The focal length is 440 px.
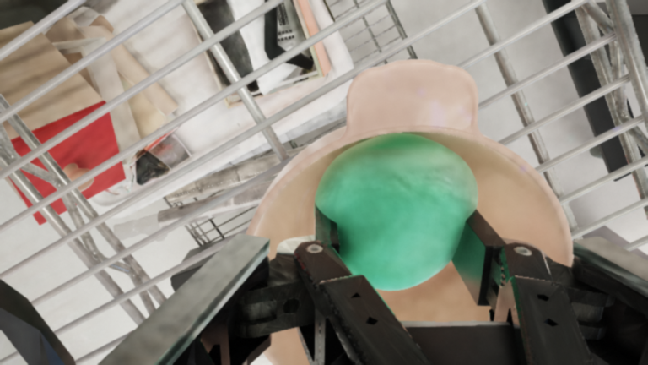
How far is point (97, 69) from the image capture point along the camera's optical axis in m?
0.44

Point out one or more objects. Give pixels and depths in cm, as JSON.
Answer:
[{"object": "green ball", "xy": [382, 211], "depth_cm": 13.4}]

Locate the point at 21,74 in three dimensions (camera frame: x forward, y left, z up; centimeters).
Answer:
(36.4, 25.3, 9.0)

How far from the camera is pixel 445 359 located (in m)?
0.09

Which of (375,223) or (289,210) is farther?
(289,210)

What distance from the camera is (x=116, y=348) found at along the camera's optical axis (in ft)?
0.26

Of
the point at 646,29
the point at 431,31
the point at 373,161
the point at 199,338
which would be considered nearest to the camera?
the point at 199,338

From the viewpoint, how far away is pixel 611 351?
11.8 cm

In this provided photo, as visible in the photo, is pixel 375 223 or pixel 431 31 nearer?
pixel 375 223

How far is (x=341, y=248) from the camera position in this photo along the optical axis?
146 mm

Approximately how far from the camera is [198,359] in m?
0.08

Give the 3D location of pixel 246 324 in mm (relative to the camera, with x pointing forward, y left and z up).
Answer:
(117, 21, -38)

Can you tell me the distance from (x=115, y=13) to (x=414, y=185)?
57.7 centimetres

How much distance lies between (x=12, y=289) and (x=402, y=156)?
0.353 feet

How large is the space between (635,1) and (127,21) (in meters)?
0.72

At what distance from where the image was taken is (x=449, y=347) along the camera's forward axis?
9.1 cm

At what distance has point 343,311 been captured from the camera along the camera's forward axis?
90 millimetres
